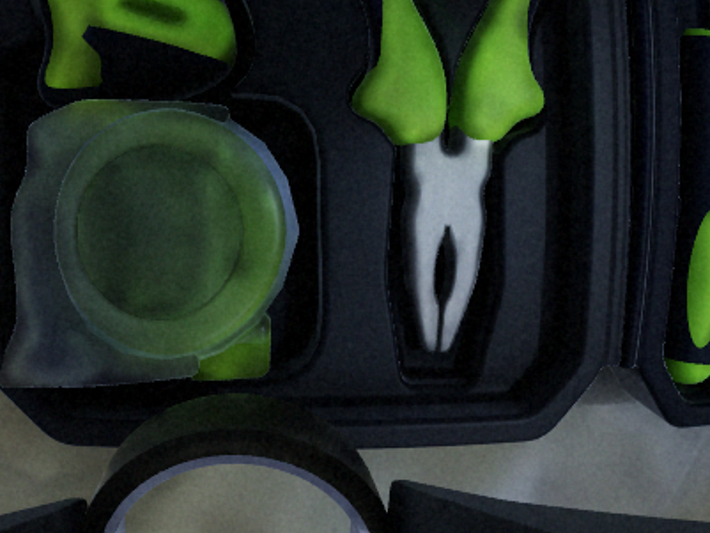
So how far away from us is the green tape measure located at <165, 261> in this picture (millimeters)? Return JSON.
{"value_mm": 130}
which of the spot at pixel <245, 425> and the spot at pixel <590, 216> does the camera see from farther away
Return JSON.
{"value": "spot at pixel <590, 216>"}
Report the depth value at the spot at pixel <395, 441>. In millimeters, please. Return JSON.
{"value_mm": 144}
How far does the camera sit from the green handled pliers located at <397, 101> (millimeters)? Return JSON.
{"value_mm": 144}
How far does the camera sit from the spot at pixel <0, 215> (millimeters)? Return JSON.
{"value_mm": 130}
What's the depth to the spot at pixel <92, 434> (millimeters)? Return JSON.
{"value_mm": 134}
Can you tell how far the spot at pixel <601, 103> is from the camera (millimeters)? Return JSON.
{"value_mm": 143}
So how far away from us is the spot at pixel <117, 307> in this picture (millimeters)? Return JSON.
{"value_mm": 129}
